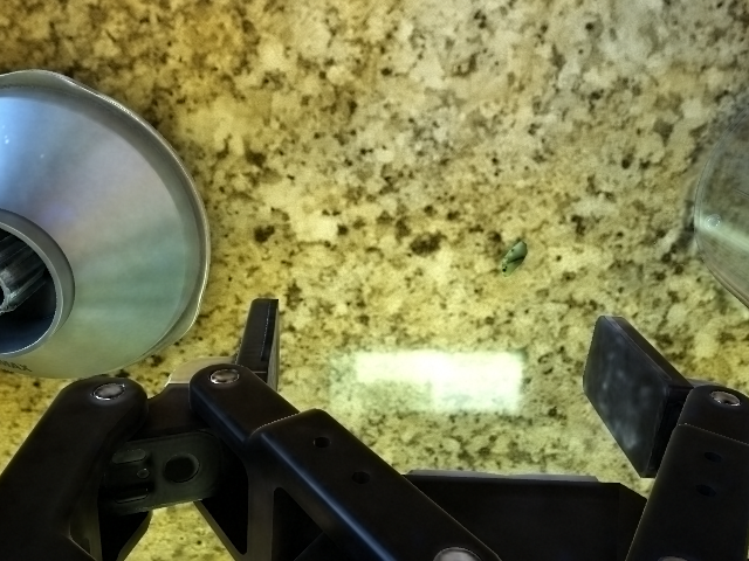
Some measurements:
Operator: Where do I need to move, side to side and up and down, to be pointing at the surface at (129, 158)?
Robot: Go 10.6 cm left and 2.6 cm up.
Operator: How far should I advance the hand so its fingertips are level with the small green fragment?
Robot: Around 14.4 cm forward.
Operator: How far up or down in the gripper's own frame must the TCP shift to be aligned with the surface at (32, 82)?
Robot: It's 5.4 cm up in the gripper's frame.
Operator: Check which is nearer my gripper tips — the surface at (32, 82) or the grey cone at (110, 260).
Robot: Looks like the grey cone.
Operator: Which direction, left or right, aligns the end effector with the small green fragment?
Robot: Right, no doubt.
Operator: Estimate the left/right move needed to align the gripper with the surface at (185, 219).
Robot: Looks like 8.8 cm left.
